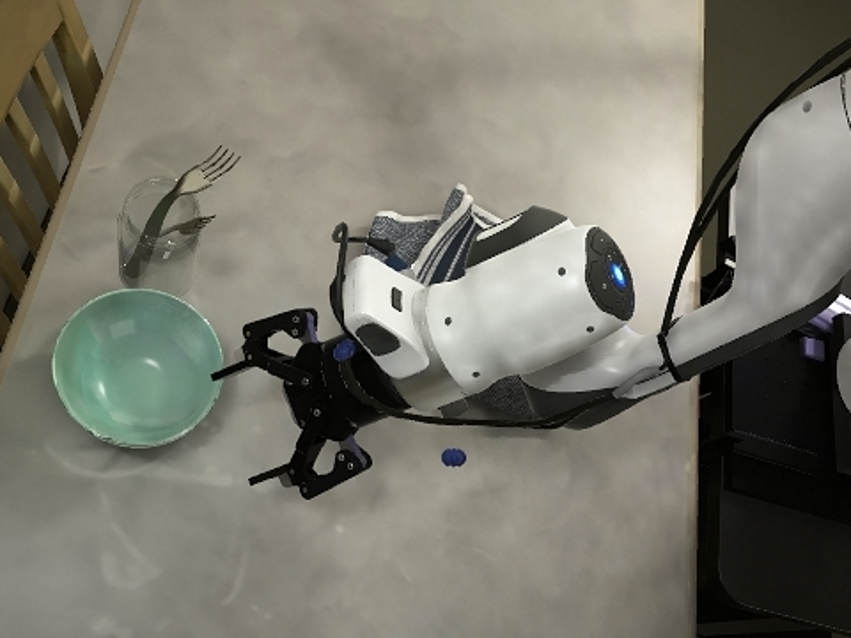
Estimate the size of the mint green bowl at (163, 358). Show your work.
True size ≈ 15.0 cm
Edges: (79, 308), (196, 425)
Size in the image = √((196 − 79)² + (425 − 308)²) = 165 px
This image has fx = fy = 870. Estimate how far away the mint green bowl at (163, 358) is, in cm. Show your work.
Distance from the camera = focal length × true size / size in the image = 870 × 15.0 / 165 = 79.1 cm
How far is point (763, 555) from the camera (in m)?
0.973
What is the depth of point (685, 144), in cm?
115.3
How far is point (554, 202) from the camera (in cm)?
106.0
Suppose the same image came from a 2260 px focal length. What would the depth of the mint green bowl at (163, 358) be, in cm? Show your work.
Distance from the camera = focal length × true size / size in the image = 2260 × 15.0 / 165 = 205.5 cm
